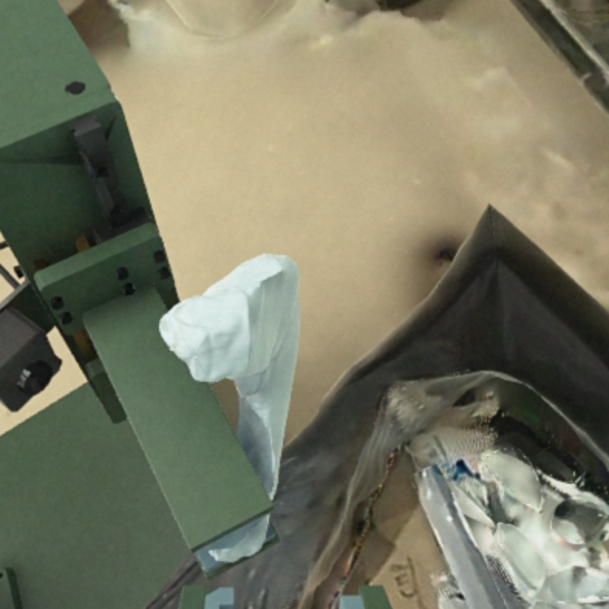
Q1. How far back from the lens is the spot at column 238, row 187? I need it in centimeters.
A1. 127 cm

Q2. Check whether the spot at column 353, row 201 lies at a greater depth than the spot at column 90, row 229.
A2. yes

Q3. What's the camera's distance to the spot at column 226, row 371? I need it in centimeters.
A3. 16 cm

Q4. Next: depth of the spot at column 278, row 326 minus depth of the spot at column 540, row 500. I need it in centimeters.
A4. -44 cm

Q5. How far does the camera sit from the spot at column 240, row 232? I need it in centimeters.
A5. 124 cm

